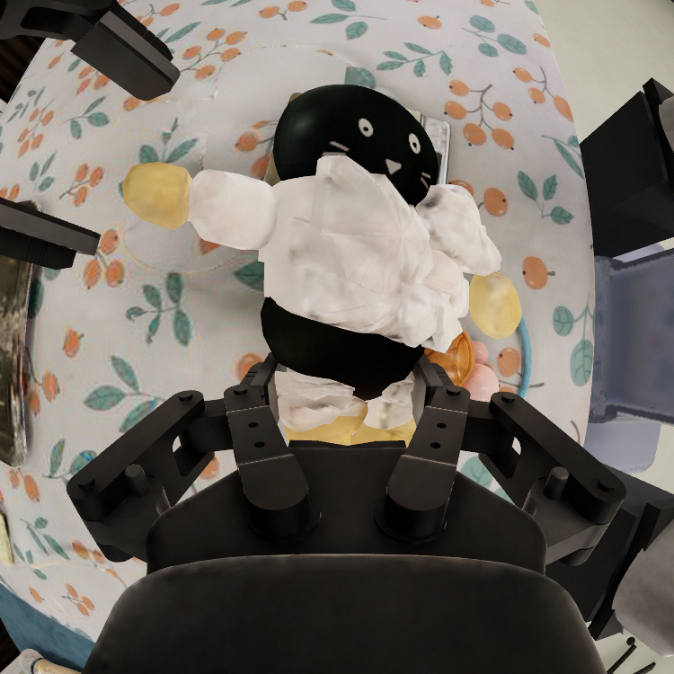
<question>Less than 6 in from the camera: is that where the blue ring at (523, 334) is?
1) No
2) Yes</question>
<answer>1)</answer>
<question>How far back from the lens is the black white plush toy at (326, 237)?
1) 4.2 in
2) 2.4 in
3) 1.4 in
4) 7.3 in</question>
<answer>1)</answer>
<question>Check whether the distance from the camera to the spot at pixel (122, 430) exceeds 4.2 in.
1) No
2) Yes</question>
<answer>2)</answer>
<question>Looking at this photo, what's the depth of the spot at pixel (431, 453)?
1) 0.7 in
2) 2.8 in
3) 1.4 in</question>
<answer>2)</answer>
<question>Give me the range from the camera to the spot at pixel (463, 158).
1) 2.1 in
2) 8.9 in
3) 18.5 in
4) 4.3 in</question>
<answer>2)</answer>
<question>In terms of distance to the camera, which is greater: the spot at pixel (261, 276) or the spot at pixel (274, 403)?
1) the spot at pixel (274, 403)
2) the spot at pixel (261, 276)</question>
<answer>2)</answer>
<question>What distance is there between the spot at pixel (199, 87) and the spot at pixel (431, 453)?
1) 2.8 in
2) 4.7 in
3) 13.0 in
4) 7.8 in</question>
<answer>3)</answer>
